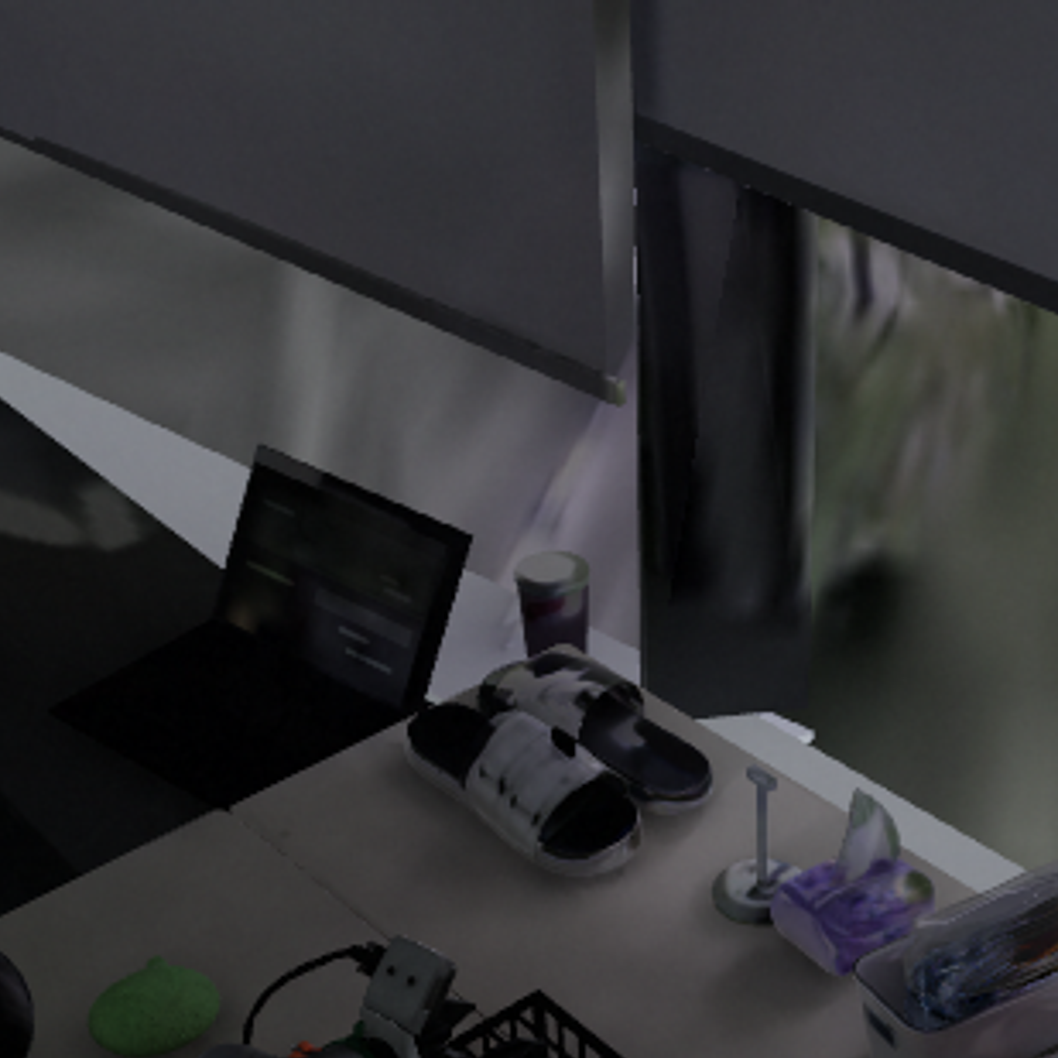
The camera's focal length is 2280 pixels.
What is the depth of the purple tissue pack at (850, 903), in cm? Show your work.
Physical size ≈ 11.8 cm
Endpoints: (808, 954), (899, 844)
Size in pixels = √((899 - 808)² + (954 - 844)²) = 143 px
Distance = focal length × physical size / size in pixels = 2280 × 11.8 / 143 = 188.1 cm
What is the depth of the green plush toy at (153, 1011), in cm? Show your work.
Physical size ≈ 9.8 cm
Endpoints: (100, 1047), (207, 976)
Size in pixels = √((207 - 100)² + (1047 - 976)²) = 128 px
Distance = focal length × physical size / size in pixels = 2280 × 9.8 / 128 = 174.6 cm
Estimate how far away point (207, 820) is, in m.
2.048
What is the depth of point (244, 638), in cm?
253.5
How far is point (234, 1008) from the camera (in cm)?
183.8
